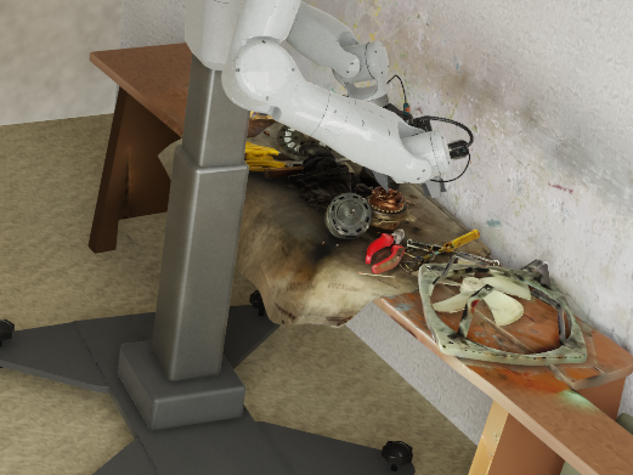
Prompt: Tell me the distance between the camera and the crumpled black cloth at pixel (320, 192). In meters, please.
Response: 3.07 meters

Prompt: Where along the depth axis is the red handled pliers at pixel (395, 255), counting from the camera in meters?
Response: 2.86 meters

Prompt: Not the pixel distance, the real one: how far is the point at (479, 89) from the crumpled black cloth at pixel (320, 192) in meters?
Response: 0.40 meters

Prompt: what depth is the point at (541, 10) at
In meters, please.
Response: 2.83 meters

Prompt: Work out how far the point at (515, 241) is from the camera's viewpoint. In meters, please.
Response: 2.99 meters

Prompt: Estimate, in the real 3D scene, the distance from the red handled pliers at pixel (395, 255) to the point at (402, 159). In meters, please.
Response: 0.48 meters

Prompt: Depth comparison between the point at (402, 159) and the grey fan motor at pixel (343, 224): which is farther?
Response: the grey fan motor at pixel (343, 224)

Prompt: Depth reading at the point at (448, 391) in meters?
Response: 3.25 meters

